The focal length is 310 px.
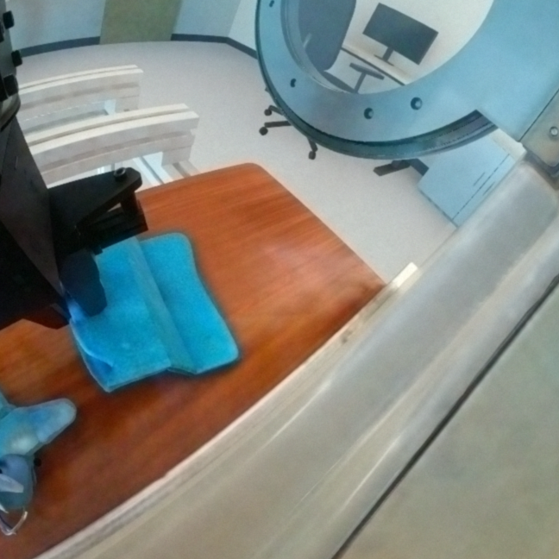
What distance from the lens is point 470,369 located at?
91mm

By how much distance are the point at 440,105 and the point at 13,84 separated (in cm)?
16.4

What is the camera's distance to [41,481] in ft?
0.351

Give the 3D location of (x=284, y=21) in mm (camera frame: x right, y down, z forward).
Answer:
(2, -202, 186)

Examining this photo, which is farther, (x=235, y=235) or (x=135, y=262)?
(x=235, y=235)

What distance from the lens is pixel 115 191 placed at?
0.316ft

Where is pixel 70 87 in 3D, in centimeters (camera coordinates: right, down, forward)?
(-25.9, -23.6, 27.1)

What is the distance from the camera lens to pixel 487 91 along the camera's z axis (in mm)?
101

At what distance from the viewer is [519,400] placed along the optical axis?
85mm

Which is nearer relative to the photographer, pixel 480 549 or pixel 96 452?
pixel 480 549

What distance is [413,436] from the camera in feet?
0.275

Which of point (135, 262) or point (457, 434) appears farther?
point (135, 262)

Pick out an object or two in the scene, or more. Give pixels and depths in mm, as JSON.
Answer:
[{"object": "blue plush toy", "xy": [18, 435], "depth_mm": 88}]

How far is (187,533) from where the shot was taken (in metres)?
0.063

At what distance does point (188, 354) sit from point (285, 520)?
11.5 cm

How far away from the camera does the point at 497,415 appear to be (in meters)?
0.085

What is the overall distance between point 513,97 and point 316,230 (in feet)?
0.727

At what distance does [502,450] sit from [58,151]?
1.117 feet
